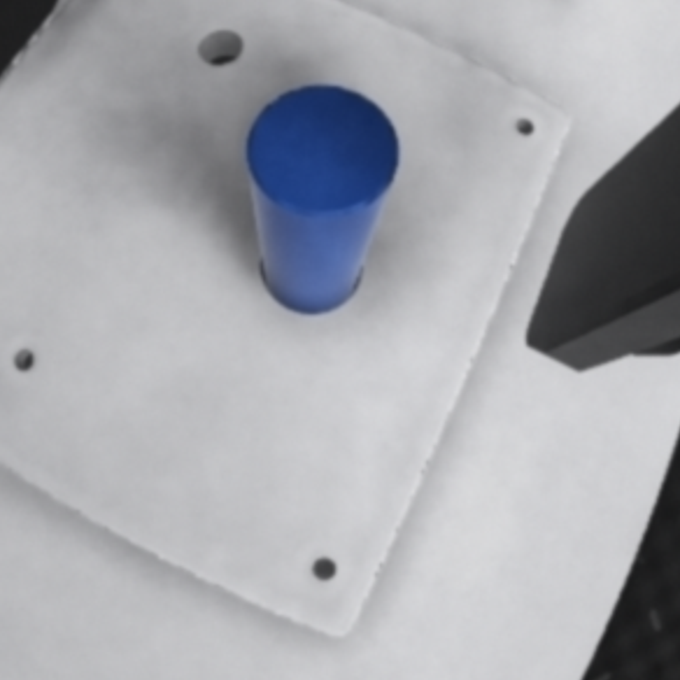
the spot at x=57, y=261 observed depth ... 98 mm
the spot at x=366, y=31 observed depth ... 111 mm
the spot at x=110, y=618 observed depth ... 95 mm
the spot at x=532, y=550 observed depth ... 102 mm
